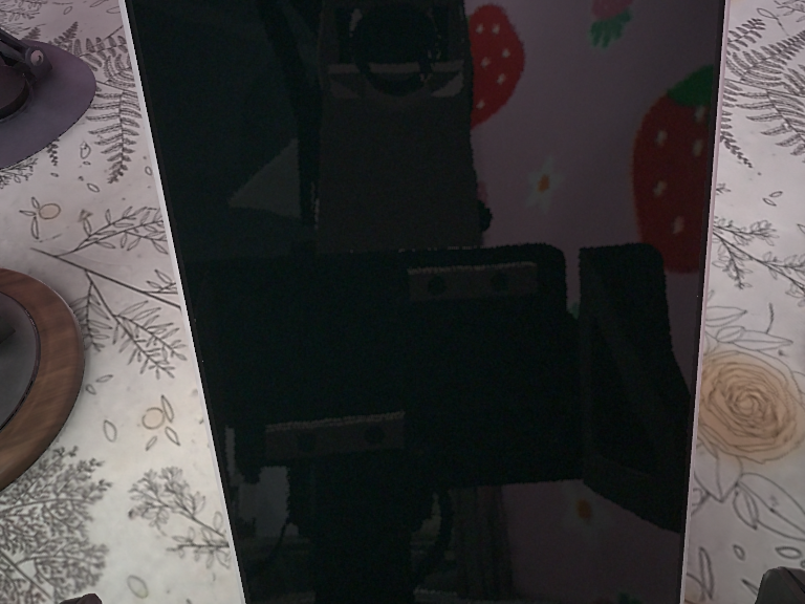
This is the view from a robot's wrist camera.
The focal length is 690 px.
Question: Measure the gap from the fingertips to the spot at pixel x=686, y=253. Give it in cm. Round it.
Answer: 6cm.

Question: By how much, and which way, is the spot at pixel x=37, y=519 off to the side of the gripper? Give it in cm. Round it.
Answer: Left 11cm.

Question: camera to the spot at pixel x=445, y=555 distance pls
Give it in cm. Round it.
Answer: 11cm.

Question: 4cm forward along the gripper axis — would that still leave it short of the spot at pixel x=37, y=519?
Answer: Yes.

